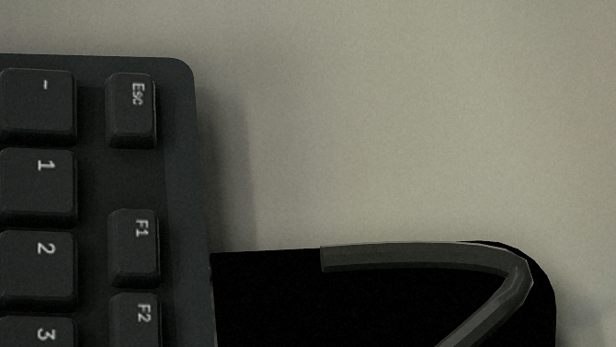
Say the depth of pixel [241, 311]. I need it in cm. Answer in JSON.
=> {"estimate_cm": 51.9}
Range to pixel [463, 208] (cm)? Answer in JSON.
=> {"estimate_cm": 54.7}
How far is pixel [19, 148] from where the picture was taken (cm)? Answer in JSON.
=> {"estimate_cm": 52.2}
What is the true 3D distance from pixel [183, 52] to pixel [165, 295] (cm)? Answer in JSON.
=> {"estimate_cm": 6.9}
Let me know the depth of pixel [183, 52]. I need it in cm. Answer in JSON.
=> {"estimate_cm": 56.0}
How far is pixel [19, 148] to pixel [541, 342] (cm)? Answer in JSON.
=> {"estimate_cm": 11.9}
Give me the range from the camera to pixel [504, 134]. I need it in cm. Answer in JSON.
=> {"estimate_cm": 55.6}
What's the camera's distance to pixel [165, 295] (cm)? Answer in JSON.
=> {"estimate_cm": 51.7}
